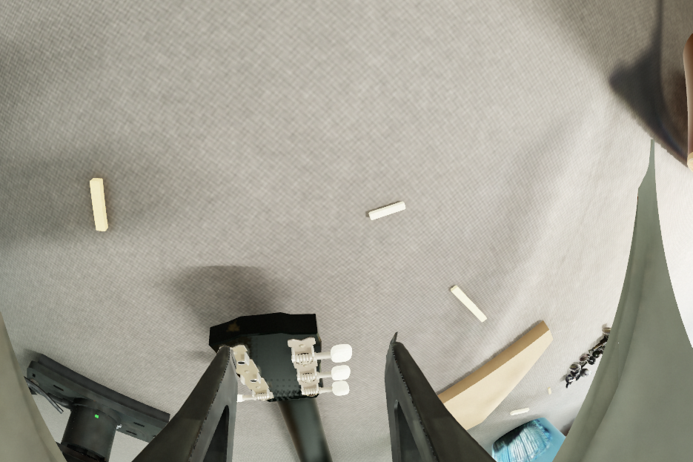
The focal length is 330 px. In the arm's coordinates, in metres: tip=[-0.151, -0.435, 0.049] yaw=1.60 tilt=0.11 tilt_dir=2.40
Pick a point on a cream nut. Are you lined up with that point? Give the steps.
Cream nut: at (99, 208)
Going straight down, the gripper lands at: (298, 203)
Error right in the picture ≈ -0.134 m
Error up in the picture ≈ 0.011 m
Picture right, in the arm's axes = (cos(yaw), sin(yaw)) = (cos(1.60), sin(1.60)) = (-0.029, 1.000)
Picture up, in the arm's axes = (-sin(yaw), cos(yaw)) = (-1.000, -0.029)
Move = error right × picture right + error up × picture up = -0.134 × (-0.029, 1.000) + 0.011 × (-1.000, -0.029) = (-0.007, -0.134) m
New position = tip + move = (-0.151, -0.435) + (-0.007, -0.134) = (-0.158, -0.569) m
Distance to move = √((-0.007)² + (-0.134)²) = 0.134 m
Lined up (within 0.02 m)? 0.134 ≥ 0.02, so no
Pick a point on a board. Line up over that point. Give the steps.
Board: at (487, 380)
Going straight down, the gripper lands at: (298, 203)
Error right in the picture ≈ 0.219 m
Error up in the picture ≈ -0.221 m
Picture right, in the arm's axes = (cos(yaw), sin(yaw)) = (cos(1.60), sin(1.60)) = (-0.029, 1.000)
Picture up, in the arm's axes = (-sin(yaw), cos(yaw)) = (-1.000, -0.029)
Move = error right × picture right + error up × picture up = 0.219 × (-0.029, 1.000) + (-0.221) × (-1.000, -0.029) = (0.215, 0.225) m
New position = tip + move = (-0.151, -0.435) + (0.215, 0.225) = (0.064, -0.210) m
Distance to move = √(0.215² + 0.225²) = 0.311 m
Lined up to begin with (within 0.02 m)? 0.311 ≥ 0.02, so no
